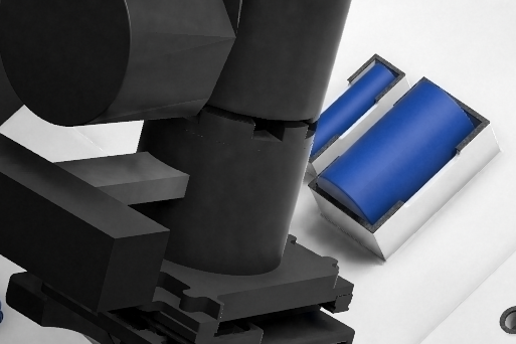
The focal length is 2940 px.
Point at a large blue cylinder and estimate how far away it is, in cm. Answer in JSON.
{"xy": [426, 148], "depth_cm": 114.7}
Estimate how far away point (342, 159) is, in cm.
114.9
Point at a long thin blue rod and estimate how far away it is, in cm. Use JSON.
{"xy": [373, 82], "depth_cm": 118.9}
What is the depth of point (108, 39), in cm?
89.2
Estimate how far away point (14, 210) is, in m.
0.92
